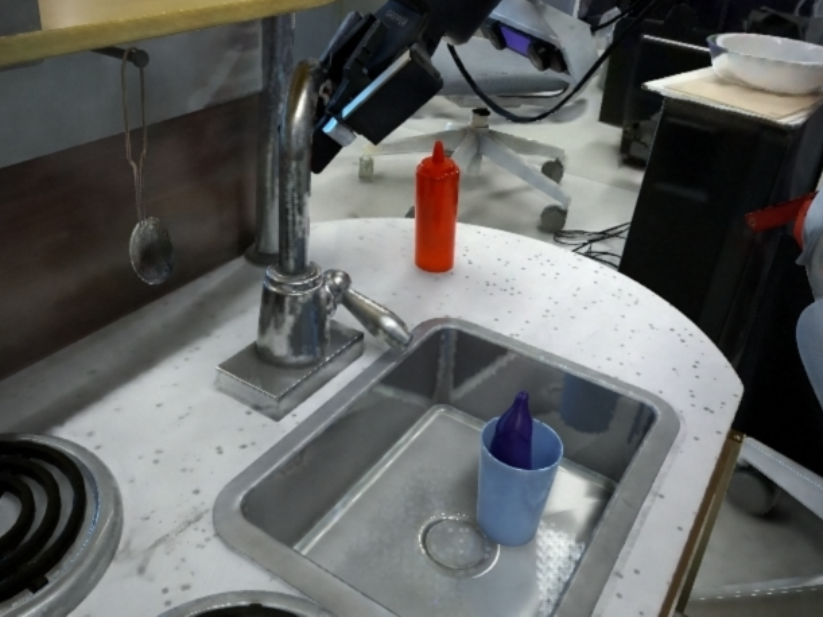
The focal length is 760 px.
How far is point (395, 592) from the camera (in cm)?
43.0
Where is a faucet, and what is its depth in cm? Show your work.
Pixel: (294, 174)
Edge pixels: (282, 271), (315, 58)
Size in the image = √((315 - 282)² + (271 - 58)²) = 216 px
Actual size ≈ 12.8 cm
Distance from the camera = focal length · actual size / size in the image = 760 · 12.8 / 216 = 45.0 cm
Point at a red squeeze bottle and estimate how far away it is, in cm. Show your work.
Pixel: (443, 185)
Edge pixels: (435, 273), (437, 141)
Size in the image = √((437 - 435)² + (273 - 141)²) = 132 px
Actual size ≈ 11.0 cm
Distance from the camera = focal length · actual size / size in the image = 760 · 11.0 / 132 = 63.3 cm
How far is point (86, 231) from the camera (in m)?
0.495
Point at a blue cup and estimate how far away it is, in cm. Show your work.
Pixel: (515, 507)
Edge pixels: (478, 479), (552, 485)
Size in the image = √((552 - 478)² + (485 - 479)²) = 74 px
Actual size ≈ 4.3 cm
Distance from the camera = focal length · actual size / size in the image = 760 · 4.3 / 74 = 44.2 cm
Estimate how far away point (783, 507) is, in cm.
117.6
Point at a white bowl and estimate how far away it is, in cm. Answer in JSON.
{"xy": [765, 55], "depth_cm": 134.2}
